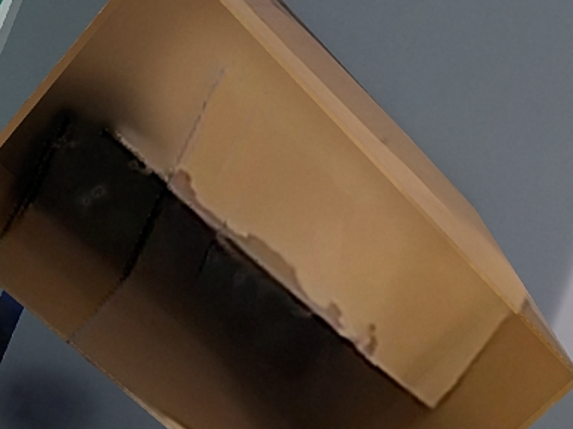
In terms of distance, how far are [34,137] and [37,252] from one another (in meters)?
0.115

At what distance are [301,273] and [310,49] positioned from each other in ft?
0.693

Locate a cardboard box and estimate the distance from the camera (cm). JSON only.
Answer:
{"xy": [293, 356], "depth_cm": 94.1}

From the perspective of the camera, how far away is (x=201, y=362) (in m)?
0.899

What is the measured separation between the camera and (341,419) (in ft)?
3.184

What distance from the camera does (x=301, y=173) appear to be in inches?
34.26

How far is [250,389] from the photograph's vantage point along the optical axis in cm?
94.6

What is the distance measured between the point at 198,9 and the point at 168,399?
13.07 inches

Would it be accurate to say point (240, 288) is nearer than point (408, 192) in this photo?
No

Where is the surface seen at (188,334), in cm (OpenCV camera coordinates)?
(-9.5, 11.5, 91.9)

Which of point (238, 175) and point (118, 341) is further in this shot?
point (238, 175)

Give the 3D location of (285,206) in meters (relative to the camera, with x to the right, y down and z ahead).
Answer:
(-0.001, -0.008, 0.881)

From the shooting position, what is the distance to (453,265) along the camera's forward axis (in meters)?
0.912

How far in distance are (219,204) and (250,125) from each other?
81 millimetres

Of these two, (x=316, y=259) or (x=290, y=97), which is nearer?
(x=290, y=97)

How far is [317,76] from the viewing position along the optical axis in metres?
0.764

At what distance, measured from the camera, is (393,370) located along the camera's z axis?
952 mm

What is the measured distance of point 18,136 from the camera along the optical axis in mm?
844
